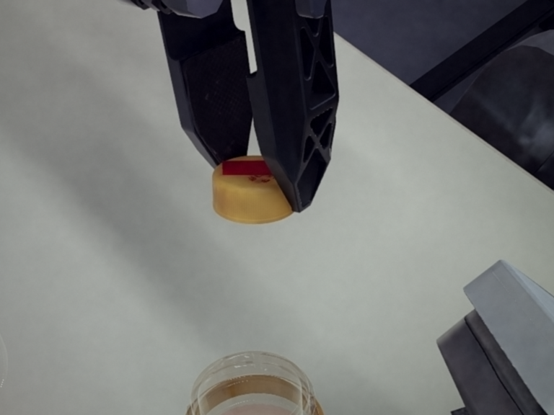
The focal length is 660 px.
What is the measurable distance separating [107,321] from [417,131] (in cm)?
18.6

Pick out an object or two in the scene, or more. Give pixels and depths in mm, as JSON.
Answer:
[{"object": "yellow bottle cap", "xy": [249, 175], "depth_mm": 217}]

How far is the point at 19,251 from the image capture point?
1.055 feet

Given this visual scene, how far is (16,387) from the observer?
28.6cm

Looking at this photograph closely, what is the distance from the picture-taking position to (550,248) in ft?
1.030

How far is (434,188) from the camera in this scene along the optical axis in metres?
0.333

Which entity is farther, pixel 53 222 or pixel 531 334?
pixel 53 222

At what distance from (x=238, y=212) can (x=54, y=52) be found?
0.236m

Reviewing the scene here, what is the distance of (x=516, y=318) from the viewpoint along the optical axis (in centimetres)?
14.2

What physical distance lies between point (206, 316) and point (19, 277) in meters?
0.095

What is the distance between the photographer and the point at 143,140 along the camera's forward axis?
1.165 ft

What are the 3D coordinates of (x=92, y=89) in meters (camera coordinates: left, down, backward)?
(0.106, -0.068, -0.376)

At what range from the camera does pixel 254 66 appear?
380 millimetres

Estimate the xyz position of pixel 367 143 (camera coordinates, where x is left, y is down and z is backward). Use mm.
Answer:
(-48, -34, -349)

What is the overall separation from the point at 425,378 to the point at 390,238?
0.069 m

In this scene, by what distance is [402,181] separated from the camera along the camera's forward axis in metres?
0.336

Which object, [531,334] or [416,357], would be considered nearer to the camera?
[531,334]

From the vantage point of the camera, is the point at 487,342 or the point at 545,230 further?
the point at 545,230
